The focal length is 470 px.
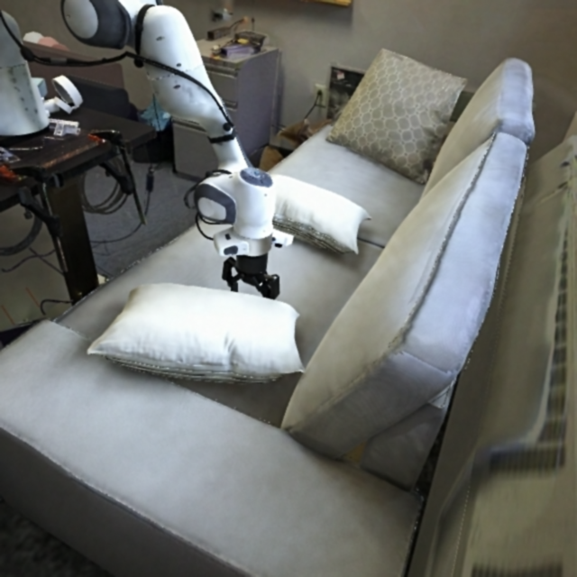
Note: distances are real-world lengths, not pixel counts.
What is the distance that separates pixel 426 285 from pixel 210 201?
1.599 feet

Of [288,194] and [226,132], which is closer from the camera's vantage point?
[226,132]

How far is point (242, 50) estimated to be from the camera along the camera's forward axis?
2.233 meters

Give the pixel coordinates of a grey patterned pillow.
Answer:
[394,120]

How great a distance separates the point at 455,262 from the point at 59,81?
116.4 centimetres

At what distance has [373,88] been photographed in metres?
2.021

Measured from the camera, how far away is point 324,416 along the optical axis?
0.759m

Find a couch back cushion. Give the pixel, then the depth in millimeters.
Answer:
[454, 242], 819 millimeters

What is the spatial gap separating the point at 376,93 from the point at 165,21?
1.367 meters

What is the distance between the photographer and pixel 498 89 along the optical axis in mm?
1583

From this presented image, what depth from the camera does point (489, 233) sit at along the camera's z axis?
33.45 inches

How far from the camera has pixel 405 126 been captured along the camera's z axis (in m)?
1.951

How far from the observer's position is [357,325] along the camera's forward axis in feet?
2.641

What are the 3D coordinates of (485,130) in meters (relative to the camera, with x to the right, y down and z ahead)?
(0.563, -0.452, 1.338)

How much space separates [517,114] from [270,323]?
3.184 ft

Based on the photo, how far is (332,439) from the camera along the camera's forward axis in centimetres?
77.2

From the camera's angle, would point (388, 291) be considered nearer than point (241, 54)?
Yes

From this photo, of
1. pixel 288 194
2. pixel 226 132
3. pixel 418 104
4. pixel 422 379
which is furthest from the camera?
pixel 418 104

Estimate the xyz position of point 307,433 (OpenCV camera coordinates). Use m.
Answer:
(0.033, 0.248, 0.803)
